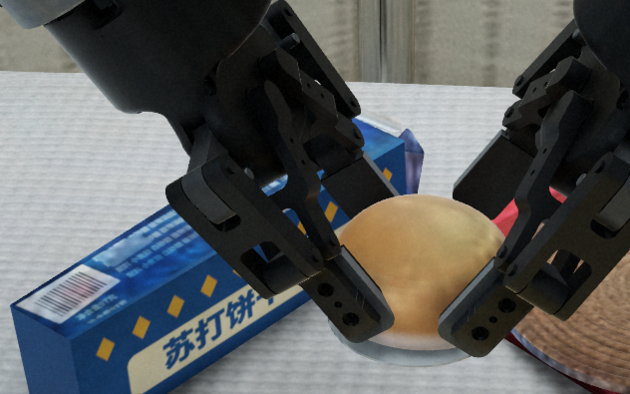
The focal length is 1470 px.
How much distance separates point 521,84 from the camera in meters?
0.610

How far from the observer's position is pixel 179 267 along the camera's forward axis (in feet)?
2.140

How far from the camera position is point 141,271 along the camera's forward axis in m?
0.651

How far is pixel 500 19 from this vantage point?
1267mm

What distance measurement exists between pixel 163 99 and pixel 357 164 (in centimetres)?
11.2

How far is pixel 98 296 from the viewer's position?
63.6 cm

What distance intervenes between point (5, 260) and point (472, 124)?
0.923ft

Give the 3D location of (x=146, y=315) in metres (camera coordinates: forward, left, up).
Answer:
(0.640, 0.073, -0.051)

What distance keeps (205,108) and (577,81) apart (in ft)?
0.451

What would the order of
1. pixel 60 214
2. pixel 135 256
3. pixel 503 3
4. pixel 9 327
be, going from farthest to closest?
pixel 503 3, pixel 60 214, pixel 9 327, pixel 135 256

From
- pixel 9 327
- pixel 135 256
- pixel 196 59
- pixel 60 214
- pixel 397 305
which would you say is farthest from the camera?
pixel 60 214

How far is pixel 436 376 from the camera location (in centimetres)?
67.1

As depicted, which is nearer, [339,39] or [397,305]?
[397,305]

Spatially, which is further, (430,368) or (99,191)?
(99,191)

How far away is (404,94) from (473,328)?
381 millimetres

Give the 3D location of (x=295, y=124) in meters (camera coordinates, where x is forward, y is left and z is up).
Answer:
(0.567, 0.007, 0.028)

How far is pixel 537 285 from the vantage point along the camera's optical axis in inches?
19.53

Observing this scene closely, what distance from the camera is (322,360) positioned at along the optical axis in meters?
0.684

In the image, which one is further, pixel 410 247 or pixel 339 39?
pixel 339 39

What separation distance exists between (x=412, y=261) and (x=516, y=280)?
7.3 centimetres

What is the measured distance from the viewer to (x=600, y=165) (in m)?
0.478

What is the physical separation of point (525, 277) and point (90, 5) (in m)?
0.176

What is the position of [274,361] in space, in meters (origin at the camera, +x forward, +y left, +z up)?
(0.685, 0.019, -0.076)
